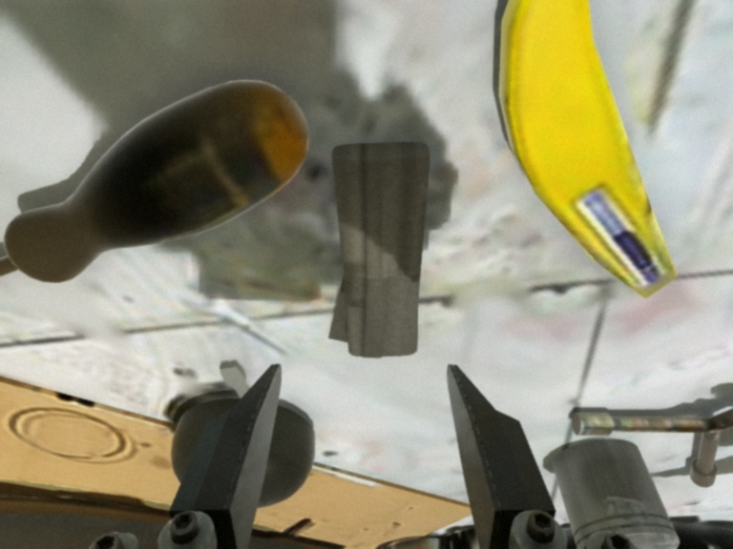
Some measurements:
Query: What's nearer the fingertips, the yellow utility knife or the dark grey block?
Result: the dark grey block
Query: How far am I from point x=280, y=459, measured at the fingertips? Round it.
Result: I'd put it at 12 centimetres.
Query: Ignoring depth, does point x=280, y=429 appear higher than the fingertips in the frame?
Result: No.
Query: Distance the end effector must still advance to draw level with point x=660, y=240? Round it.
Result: 3 centimetres from the fingertips.
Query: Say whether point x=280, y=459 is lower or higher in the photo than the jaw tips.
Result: In the photo, point x=280, y=459 appears lower than the jaw tips.
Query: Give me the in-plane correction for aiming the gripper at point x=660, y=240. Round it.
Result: 10 centimetres to the right and 3 centimetres up to line up with point x=660, y=240.
